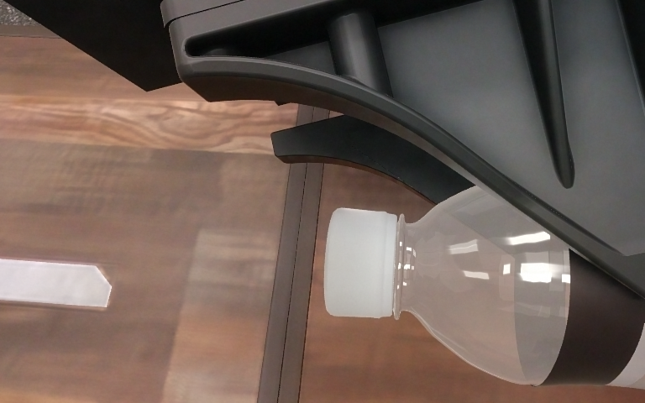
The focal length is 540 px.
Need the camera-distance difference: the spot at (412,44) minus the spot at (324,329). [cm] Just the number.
-18
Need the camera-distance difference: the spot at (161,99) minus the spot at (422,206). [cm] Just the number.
5
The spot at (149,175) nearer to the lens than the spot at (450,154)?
no
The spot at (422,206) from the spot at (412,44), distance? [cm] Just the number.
21
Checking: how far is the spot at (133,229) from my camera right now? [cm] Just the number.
34
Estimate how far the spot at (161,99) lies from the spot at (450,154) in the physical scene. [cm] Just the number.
31
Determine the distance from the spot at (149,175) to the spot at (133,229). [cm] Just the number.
4
